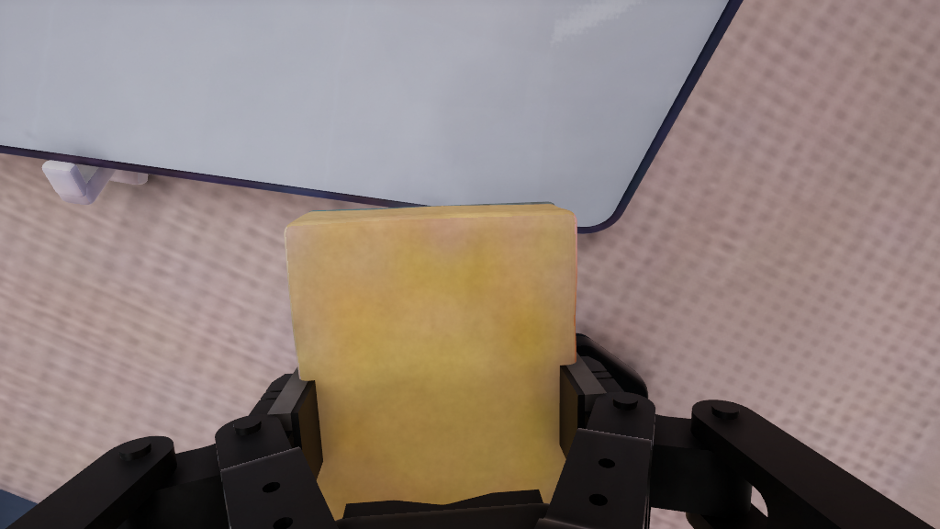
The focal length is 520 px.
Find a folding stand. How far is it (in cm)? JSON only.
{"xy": [75, 189], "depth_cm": 20.3}
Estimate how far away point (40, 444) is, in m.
0.274
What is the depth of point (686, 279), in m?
0.279
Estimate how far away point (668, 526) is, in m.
0.310
